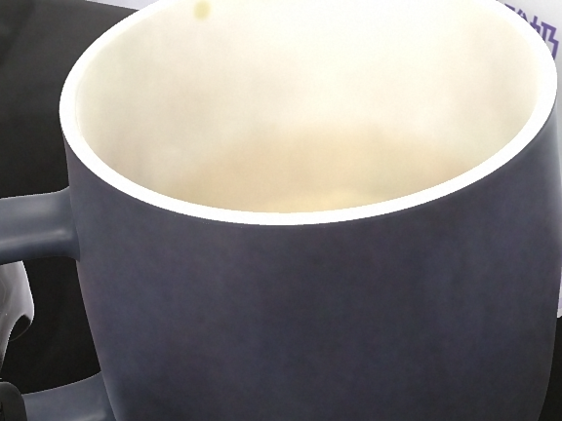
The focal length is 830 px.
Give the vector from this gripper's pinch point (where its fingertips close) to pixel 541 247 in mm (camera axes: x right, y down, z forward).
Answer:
(29, -26, 2)

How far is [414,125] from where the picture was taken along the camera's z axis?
0.602 ft

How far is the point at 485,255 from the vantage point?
11.5cm

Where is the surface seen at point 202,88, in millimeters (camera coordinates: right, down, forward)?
(-17, -26, 175)

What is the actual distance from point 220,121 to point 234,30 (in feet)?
0.075

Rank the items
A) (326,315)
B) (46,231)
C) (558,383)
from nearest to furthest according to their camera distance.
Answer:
(326,315) → (46,231) → (558,383)

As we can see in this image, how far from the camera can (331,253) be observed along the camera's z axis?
4.20 inches

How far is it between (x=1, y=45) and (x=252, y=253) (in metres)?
0.271

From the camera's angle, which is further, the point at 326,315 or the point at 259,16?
the point at 259,16

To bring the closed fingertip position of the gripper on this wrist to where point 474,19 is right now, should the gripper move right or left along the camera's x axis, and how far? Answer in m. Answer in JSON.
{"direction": "right", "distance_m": 0.025}

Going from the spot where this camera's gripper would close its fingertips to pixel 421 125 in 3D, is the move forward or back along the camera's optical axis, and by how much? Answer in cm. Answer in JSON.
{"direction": "forward", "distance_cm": 5.8}

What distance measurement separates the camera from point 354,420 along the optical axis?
0.399ft

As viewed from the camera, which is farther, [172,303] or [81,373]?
[81,373]

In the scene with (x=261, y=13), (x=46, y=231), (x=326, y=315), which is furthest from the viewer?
(x=261, y=13)

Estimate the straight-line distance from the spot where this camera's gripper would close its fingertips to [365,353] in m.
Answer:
0.015

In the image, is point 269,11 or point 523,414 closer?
point 523,414

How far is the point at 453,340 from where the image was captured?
0.119 metres

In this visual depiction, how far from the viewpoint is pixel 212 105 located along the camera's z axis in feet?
0.591

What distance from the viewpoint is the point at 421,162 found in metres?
0.189

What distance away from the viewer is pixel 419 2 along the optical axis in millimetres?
159

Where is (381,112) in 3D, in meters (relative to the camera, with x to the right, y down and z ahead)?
(0.023, -0.022, 0.185)

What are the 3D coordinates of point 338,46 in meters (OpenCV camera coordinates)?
(0.012, -0.035, 0.175)

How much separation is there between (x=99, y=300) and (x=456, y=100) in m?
0.084

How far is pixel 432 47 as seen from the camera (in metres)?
0.165

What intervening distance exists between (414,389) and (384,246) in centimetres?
2.6
